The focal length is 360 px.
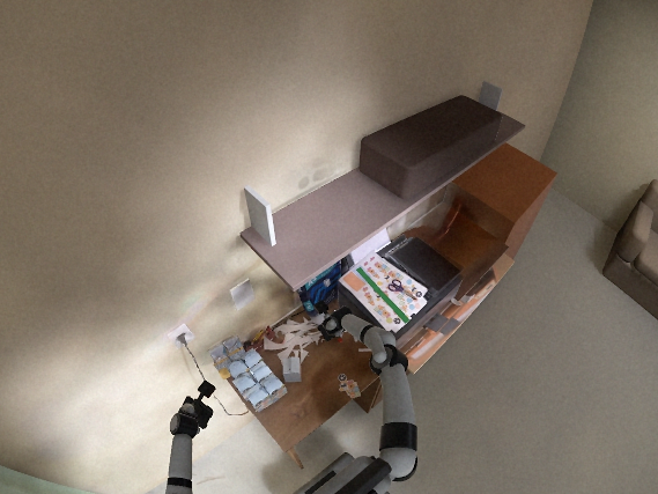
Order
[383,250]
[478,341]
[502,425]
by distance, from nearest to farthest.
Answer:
1. [383,250]
2. [502,425]
3. [478,341]

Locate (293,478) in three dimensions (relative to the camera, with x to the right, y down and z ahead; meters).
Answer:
(-0.212, 1.345, 1.805)

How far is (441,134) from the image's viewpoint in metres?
1.19

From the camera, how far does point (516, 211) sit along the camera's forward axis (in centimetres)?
177.0

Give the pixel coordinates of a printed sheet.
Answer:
(355, 284)

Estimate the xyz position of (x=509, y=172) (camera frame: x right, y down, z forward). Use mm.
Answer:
(1106, -452, 2001)

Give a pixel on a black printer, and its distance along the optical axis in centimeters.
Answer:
(413, 262), 152.3 centimeters

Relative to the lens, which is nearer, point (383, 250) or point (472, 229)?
point (383, 250)

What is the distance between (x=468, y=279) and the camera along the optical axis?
5.439 ft

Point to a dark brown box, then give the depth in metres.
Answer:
[419,156], 1.088 metres

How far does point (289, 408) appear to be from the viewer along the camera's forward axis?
4.119ft

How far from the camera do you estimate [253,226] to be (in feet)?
3.42

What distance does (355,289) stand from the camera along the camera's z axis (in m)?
1.43

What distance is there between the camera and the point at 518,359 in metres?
2.29

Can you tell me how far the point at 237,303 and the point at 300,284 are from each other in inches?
15.76

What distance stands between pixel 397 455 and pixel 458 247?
1.31 meters

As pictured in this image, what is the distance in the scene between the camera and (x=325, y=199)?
1.14m

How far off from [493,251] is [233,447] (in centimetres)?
188.0

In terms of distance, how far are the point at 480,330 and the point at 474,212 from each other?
103.5cm

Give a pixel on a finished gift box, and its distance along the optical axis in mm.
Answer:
(278, 392), 1237 mm

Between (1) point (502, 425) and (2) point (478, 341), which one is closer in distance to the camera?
(1) point (502, 425)
